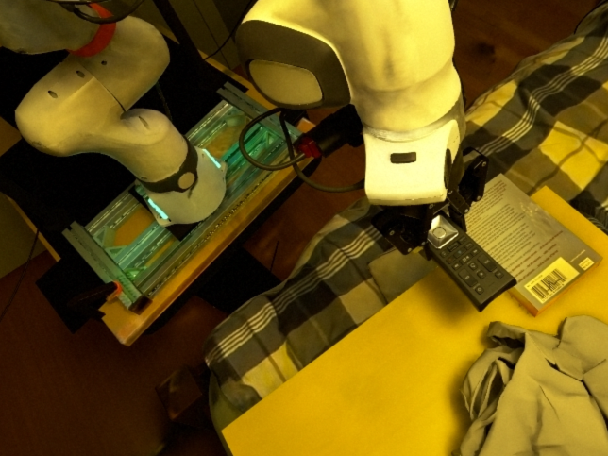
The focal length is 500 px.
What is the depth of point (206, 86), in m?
1.239
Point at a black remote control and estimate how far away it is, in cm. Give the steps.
Location: (471, 269)
Edges: (448, 276), (479, 245)
Apparent size = √((479 - 448)² + (276 - 245)²) = 44 px
Real size ≈ 5.0 cm
Distance = focal length · real size / apparent size = 500 · 5.0 / 44 = 56.8 cm
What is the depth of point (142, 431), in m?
1.738
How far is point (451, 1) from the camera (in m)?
0.486
